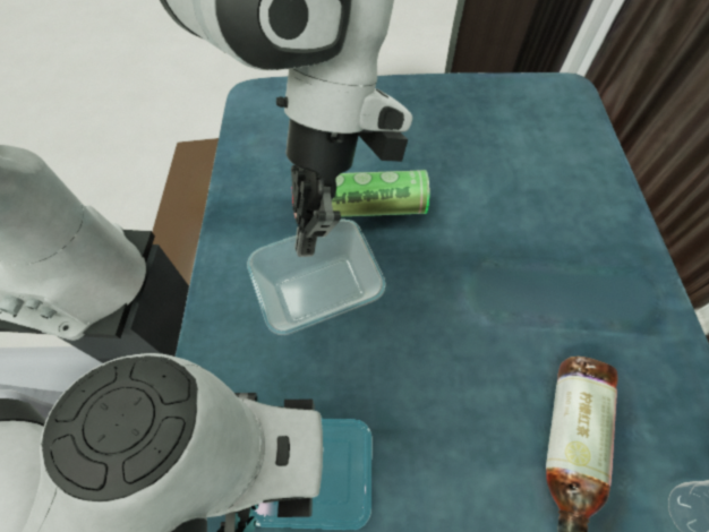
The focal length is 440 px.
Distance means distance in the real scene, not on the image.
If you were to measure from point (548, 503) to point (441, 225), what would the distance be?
0.396 meters

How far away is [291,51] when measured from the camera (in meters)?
0.339

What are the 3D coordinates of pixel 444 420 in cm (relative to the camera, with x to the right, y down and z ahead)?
(11.3, 19.4, 55.1)

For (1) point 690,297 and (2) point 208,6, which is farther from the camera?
(1) point 690,297

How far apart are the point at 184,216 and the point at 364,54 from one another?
108.6 cm

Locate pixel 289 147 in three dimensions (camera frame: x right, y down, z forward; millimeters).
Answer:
(-69, -125, 462)

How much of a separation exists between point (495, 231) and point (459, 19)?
1007 mm

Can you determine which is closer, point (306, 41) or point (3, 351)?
point (306, 41)

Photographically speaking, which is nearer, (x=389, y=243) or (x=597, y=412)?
(x=597, y=412)

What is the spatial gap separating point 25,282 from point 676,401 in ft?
2.709

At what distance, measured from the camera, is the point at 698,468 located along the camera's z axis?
1.720ft

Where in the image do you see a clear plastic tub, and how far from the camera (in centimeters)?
(291, 297), 56.1 centimeters

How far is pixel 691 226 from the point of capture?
37.15 inches

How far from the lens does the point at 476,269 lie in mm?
656

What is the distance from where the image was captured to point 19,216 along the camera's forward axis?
44.0cm

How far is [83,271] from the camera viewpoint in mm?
543

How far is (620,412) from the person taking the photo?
0.555 m

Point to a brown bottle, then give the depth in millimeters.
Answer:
[579,437], 486 millimeters

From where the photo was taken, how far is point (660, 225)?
1.003 metres
